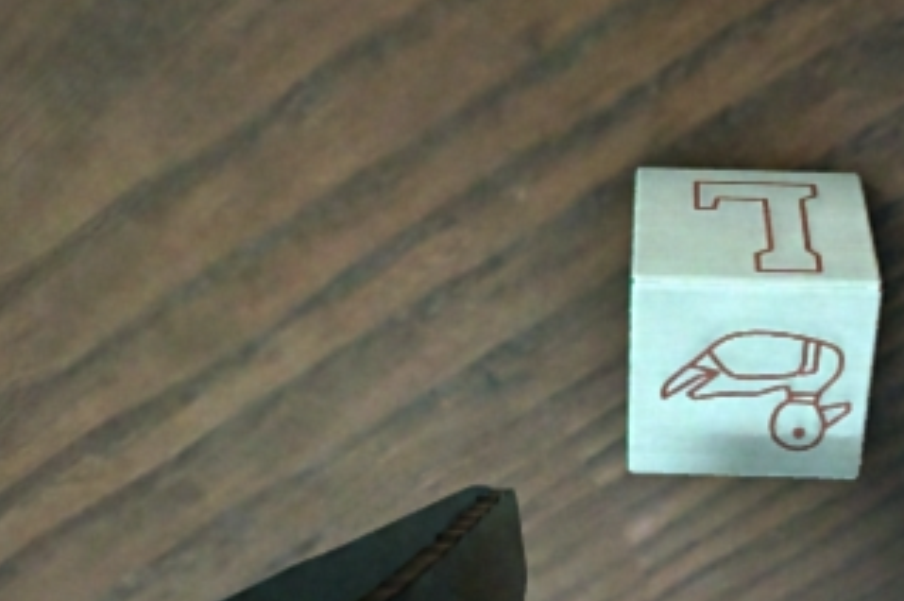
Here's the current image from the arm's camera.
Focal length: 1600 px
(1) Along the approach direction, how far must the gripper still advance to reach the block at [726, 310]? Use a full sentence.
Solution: Along the tool axis, the block at [726, 310] sits beyond the tool tip by 3.9 cm.
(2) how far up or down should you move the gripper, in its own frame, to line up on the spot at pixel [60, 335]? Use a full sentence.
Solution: The gripper's vertical error to the spot at pixel [60, 335], expressed in its own frame, is 1.1 cm down.
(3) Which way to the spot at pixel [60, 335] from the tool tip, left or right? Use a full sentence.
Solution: To bring the tool in line with the spot at pixel [60, 335], nudge it left.
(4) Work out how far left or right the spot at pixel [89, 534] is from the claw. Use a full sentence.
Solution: Lining my fingers up with the spot at pixel [89, 534] takes a sideways move of 9.9 cm to the left.
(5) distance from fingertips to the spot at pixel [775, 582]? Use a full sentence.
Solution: Measured at the fingertips, my distance to the spot at pixel [775, 582] is 9.5 cm.
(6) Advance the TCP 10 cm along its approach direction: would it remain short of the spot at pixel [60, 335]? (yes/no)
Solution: No
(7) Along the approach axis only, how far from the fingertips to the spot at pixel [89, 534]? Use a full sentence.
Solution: The remaining forward travel before the fingers are even with the spot at pixel [89, 534] is 7.6 cm.
